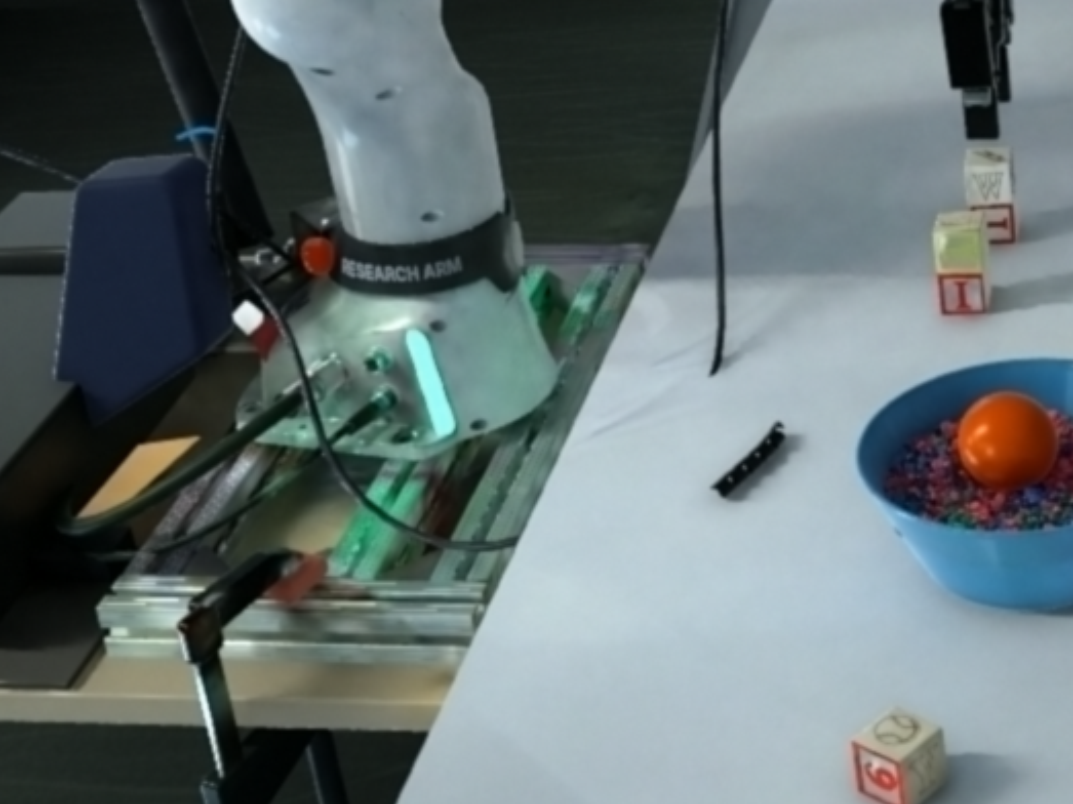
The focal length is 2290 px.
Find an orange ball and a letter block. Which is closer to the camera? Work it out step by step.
Orange ball: at (1004, 433), depth: about 117.3 cm
Letter block: at (907, 743), depth: about 102.6 cm
Comparison: 102.6 < 117.3
Answer: letter block
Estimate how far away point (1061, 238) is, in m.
1.545
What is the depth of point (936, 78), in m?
1.834
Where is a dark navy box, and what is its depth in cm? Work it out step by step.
Pixel: (126, 259)
Endpoints: (129, 158), (147, 393)
Size in pixels = sqrt((147 - 129)^2 + (393 - 158)^2) = 236 px
Actual size: about 16.4 cm
Depth = focal length * actual size / size in pixels = 2290 * 16.4 / 236 = 159.1 cm
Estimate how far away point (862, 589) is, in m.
1.194
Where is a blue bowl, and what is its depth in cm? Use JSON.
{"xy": [967, 558], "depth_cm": 113.1}
